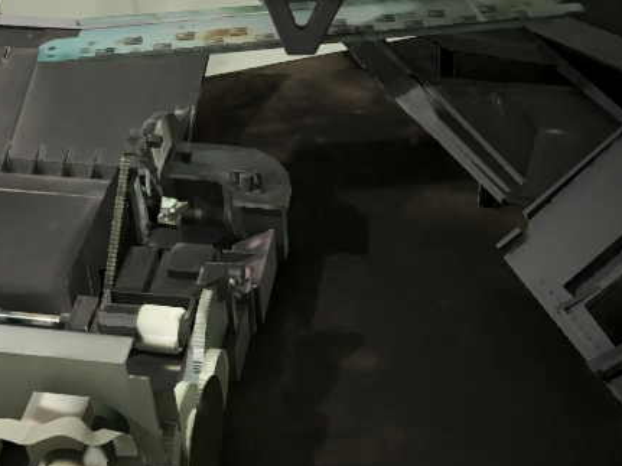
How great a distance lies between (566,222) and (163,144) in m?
0.222

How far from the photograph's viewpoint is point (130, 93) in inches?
25.35

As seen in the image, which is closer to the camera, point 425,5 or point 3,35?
point 425,5

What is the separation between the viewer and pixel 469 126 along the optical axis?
0.532m

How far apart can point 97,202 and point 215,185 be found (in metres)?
0.068

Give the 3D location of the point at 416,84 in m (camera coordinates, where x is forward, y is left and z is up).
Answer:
(0.550, -0.054, 0.076)

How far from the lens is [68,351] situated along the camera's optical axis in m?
0.389

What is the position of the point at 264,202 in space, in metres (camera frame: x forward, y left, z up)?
(0.547, 0.023, 0.015)

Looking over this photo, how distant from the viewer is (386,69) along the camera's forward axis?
1.846 feet

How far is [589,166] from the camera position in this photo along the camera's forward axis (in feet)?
1.619

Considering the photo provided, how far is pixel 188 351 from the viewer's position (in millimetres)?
476

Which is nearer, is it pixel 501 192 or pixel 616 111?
pixel 501 192

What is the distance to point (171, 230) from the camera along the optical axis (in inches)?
21.27

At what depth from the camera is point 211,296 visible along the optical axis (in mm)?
474

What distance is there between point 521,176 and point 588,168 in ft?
0.110

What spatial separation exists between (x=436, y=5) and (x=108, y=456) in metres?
0.286

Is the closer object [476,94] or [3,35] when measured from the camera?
[476,94]
